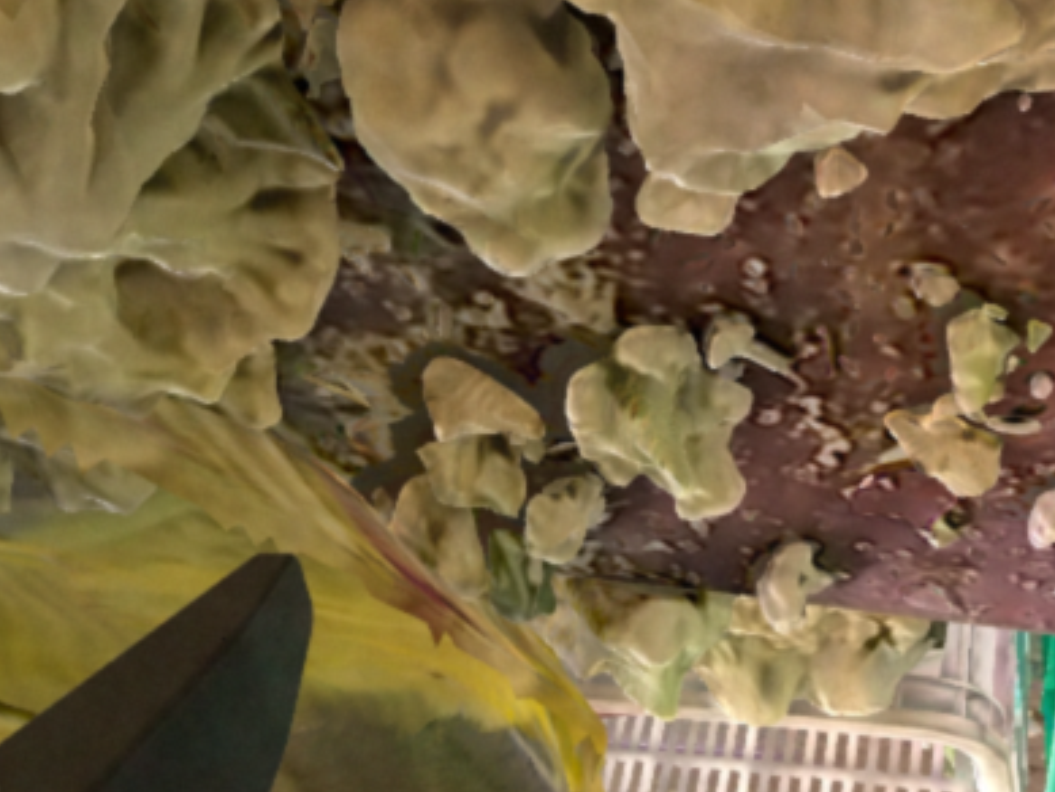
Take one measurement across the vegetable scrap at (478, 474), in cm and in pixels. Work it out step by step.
Actual size ≈ 3.3 cm
Edges: (428, 478), (522, 472)
Size in pixels = √((522 − 428)² + (478 − 472)²) = 94 px
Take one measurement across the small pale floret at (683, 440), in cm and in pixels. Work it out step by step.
Actual size ≈ 6.5 cm
Edges: (599, 360), (742, 497)
Size in pixels = √((742 − 599)² + (497 − 360)²) = 198 px
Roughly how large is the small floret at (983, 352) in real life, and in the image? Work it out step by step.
Actual size ≈ 2.7 cm
Edges: (983, 312), (983, 406)
Size in pixels = 406 − 312 = 94 px
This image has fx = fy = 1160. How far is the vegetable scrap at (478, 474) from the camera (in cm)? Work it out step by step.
Distance = focal length × actual size / size in pixels = 1160 × 3.3 / 94 = 40.7 cm
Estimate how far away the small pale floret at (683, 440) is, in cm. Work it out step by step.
Distance = focal length × actual size / size in pixels = 1160 × 6.5 / 198 = 38.1 cm
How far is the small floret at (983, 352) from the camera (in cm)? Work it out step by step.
Distance = focal length × actual size / size in pixels = 1160 × 2.7 / 94 = 33.3 cm
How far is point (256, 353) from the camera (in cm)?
38.6
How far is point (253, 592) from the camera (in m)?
0.110
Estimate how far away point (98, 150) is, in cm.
24.5
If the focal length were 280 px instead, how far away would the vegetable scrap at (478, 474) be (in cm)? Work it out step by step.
Distance = focal length × actual size / size in pixels = 280 × 3.3 / 94 = 9.8 cm
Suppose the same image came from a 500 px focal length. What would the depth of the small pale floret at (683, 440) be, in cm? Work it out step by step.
Distance = focal length × actual size / size in pixels = 500 × 6.5 / 198 = 16.4 cm
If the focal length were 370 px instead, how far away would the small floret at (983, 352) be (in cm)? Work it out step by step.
Distance = focal length × actual size / size in pixels = 370 × 2.7 / 94 = 10.6 cm
